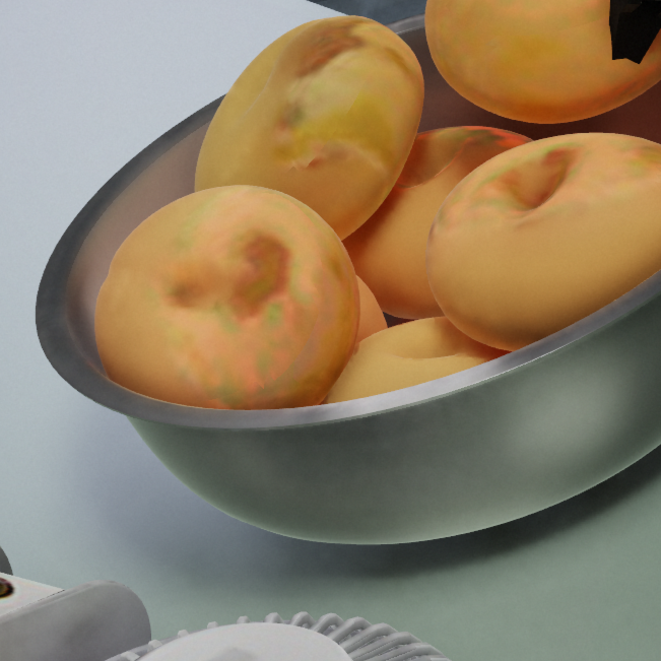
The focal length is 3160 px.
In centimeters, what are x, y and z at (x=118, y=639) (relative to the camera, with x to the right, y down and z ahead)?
(-6.5, 9.4, 96.4)

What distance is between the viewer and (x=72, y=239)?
110.5cm

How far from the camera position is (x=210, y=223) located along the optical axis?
102.4 centimetres

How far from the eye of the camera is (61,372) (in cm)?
102.7

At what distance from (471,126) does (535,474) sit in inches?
7.78

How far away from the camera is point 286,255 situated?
1012mm

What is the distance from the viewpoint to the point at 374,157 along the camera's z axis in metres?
1.082

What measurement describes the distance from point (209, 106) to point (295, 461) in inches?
8.62

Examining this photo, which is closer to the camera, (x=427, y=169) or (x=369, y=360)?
(x=369, y=360)

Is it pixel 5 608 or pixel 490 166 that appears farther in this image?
pixel 490 166

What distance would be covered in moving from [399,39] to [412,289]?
89mm

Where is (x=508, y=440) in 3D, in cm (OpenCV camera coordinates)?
(5.5, 3.4, 97.1)

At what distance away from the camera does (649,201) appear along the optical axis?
38.41 inches

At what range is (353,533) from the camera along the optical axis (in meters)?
1.007

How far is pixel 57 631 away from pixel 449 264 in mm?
168

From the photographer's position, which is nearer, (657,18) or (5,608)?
(5,608)

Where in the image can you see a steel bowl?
(500, 455)

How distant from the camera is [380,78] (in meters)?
1.088
